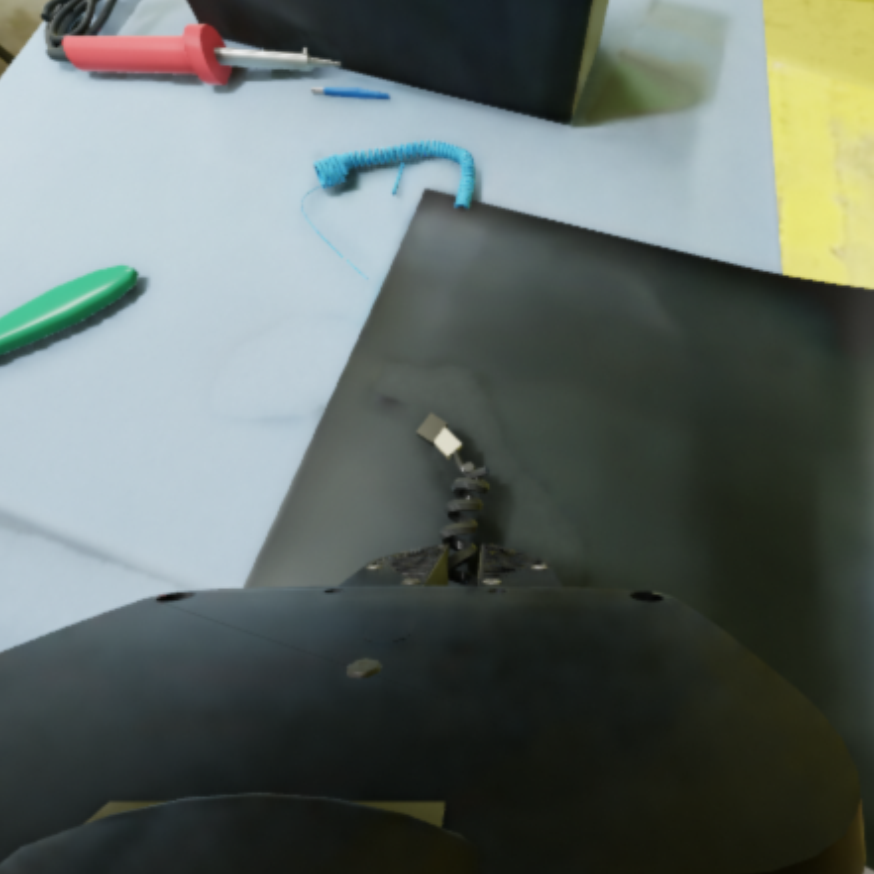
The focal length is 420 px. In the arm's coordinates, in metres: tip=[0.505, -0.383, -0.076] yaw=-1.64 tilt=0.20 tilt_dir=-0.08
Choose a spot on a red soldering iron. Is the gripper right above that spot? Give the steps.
Red soldering iron: at (215, 60)
Spot straight below the gripper: (479, 572)
Offset right in the image ≈ -0.189 m
Offset up in the image ≈ 0.344 m
Image right, in the arm's axes = (cos(yaw), sin(yaw)) = (cos(-1.64), sin(-1.64)) = (-0.069, -0.998)
Image up, in the arm's axes = (-sin(yaw), cos(yaw)) = (0.998, -0.069)
Move = offset right · image right + offset up · image up = -0.189 · (-0.069, -0.998) + 0.344 · (0.998, -0.069) = (0.356, 0.165) m
New position = tip + move = (0.505, -0.383) + (0.356, 0.165) = (0.861, -0.218) m
Distance to move = √(0.356² + 0.165²) = 0.392 m
Lined up (within 0.02 m)? 0.392 ≥ 0.02, so no
